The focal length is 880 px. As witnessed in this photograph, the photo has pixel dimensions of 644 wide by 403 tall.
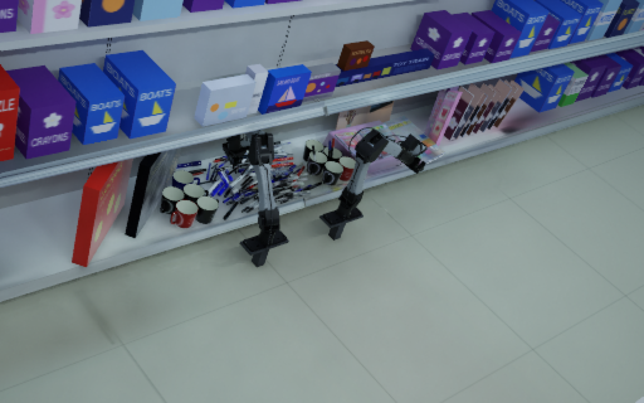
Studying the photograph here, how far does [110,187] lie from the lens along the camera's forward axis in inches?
129.06

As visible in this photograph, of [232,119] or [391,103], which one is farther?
[391,103]

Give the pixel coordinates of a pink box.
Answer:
[442,116]

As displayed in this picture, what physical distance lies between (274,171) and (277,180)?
4.8cm

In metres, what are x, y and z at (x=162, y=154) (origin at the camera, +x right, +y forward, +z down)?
(-0.628, 3.469, -0.186)

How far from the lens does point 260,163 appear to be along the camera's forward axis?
12.040ft

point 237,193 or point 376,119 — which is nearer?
point 237,193

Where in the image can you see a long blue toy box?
[375, 67]

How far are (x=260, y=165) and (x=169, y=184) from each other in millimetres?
449

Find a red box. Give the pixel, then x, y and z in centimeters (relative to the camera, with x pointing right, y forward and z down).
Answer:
(107, 190), at (-79.4, 325.6, -4.0)

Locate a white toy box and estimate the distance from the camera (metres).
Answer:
(240, 90), 3.472 metres

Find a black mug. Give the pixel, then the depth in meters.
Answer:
[317,166], 4.199 meters

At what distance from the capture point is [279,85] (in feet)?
11.74

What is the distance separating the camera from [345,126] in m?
4.52

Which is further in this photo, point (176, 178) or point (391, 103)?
point (391, 103)

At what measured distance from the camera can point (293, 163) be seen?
424.0 cm

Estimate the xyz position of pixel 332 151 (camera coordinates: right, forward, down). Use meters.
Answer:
(0.052, 4.311, -0.244)

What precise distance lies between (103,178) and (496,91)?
2526 millimetres

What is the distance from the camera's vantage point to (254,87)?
3517 millimetres

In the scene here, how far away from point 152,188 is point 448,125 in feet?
6.40

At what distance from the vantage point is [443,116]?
4.67m

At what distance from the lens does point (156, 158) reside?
3.40m
